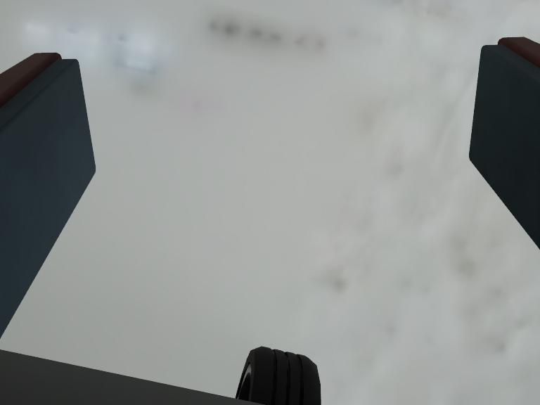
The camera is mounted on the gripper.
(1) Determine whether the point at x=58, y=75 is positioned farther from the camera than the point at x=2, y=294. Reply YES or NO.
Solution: YES
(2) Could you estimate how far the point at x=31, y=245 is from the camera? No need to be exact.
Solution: 8 centimetres
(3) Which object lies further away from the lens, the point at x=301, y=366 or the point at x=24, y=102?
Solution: The point at x=301, y=366
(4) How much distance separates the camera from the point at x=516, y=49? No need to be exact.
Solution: 9 centimetres
